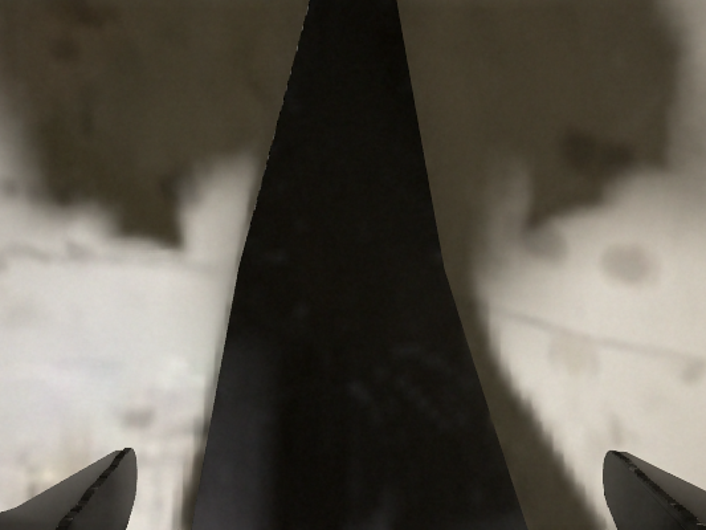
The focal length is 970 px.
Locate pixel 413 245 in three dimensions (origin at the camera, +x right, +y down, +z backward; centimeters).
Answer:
(0.9, -0.3, -14.6)

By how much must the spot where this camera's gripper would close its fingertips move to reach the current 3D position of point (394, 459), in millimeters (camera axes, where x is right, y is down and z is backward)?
(4, 0, -1)

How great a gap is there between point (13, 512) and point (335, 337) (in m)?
0.05

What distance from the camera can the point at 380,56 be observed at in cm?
14.5

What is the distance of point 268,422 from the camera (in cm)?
14.2

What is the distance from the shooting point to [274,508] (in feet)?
0.47

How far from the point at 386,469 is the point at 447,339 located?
21mm

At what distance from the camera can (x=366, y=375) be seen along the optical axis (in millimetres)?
141

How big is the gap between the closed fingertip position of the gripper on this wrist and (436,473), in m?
0.01

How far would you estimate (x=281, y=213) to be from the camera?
0.14 metres

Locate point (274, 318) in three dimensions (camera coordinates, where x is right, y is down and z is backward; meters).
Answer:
(-0.011, 0.008, -0.142)

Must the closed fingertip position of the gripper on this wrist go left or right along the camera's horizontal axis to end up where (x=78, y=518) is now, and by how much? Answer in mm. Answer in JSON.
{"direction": "left", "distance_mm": 33}

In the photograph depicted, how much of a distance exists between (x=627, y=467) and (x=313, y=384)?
0.04 m

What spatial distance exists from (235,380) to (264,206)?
0.03 metres

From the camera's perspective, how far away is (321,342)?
140mm

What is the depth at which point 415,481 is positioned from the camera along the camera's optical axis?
14.4 cm

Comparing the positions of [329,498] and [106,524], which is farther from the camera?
[329,498]

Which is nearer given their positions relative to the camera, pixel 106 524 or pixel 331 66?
pixel 106 524

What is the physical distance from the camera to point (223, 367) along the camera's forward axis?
14.6 centimetres

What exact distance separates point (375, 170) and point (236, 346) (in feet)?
0.11

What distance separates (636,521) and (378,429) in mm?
38

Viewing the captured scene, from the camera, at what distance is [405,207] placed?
146 millimetres

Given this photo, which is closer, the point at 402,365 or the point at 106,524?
the point at 106,524

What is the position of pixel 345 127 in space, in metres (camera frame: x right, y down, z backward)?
(-0.001, -0.020, -0.145)
